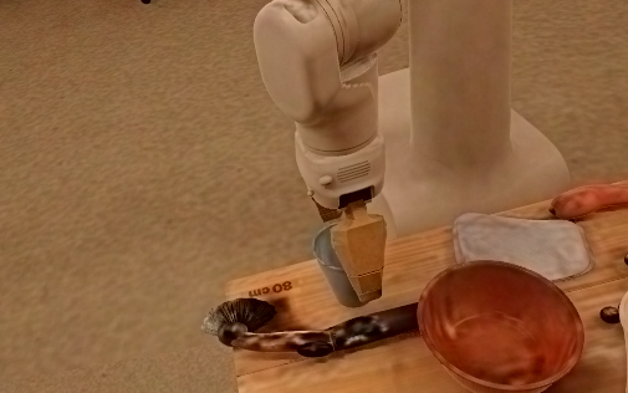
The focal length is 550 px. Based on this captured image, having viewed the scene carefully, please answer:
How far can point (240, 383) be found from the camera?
24.00 inches

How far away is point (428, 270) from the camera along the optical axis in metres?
0.698

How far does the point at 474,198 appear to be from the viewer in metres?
1.038

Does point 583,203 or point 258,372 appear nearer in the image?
point 258,372

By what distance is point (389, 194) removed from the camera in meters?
1.060

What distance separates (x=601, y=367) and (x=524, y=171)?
1.770ft

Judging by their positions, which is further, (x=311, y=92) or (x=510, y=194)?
(x=510, y=194)

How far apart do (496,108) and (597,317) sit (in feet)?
1.406

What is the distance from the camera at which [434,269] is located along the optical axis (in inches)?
27.48

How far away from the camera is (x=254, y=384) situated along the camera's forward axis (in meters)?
0.607

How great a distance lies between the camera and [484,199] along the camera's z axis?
104.2 cm

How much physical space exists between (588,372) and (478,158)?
1.599 ft

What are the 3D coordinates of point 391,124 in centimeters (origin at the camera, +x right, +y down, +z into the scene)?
(16.7, -15.8, 121.9)

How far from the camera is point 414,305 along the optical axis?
62.6 cm

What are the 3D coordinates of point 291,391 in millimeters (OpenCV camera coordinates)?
(-25, 205, 596)

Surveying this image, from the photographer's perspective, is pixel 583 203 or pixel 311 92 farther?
pixel 583 203

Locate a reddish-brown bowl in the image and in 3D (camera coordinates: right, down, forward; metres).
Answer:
[519,336], at (0.212, 0.145, 0.607)

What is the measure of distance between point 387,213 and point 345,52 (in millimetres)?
656
